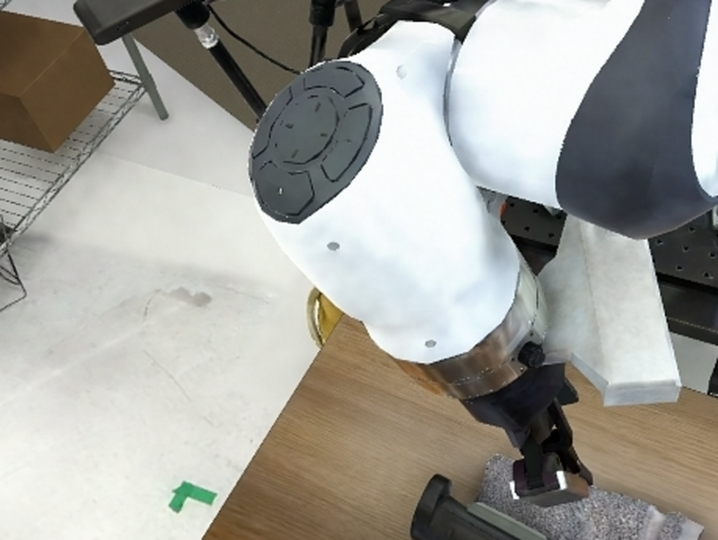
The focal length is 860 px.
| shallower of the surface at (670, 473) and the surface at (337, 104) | the surface at (337, 104) |
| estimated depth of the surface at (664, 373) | 41.2 cm |
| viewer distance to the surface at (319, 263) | 36.2 cm |
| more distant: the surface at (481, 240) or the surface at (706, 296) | the surface at (706, 296) |
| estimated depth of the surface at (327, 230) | 34.4 cm |
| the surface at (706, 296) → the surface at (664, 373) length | 41.7 cm |
